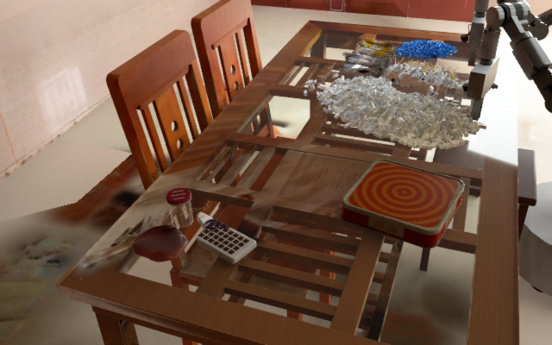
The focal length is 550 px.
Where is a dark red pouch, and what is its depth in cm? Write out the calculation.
Location: (162, 246)
Edges: (132, 243), (187, 243)
Size in pixels = 187 - 132 = 55 px
Physical size ≈ 12.6 cm
Distance = focal length · physical size / size in pixels = 550 · 12.6 / 55 = 126.0 cm
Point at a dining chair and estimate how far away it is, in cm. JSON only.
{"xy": [225, 21], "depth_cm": 190.9}
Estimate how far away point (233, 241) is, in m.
1.260
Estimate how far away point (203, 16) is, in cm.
178.3
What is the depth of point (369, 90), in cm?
187.7
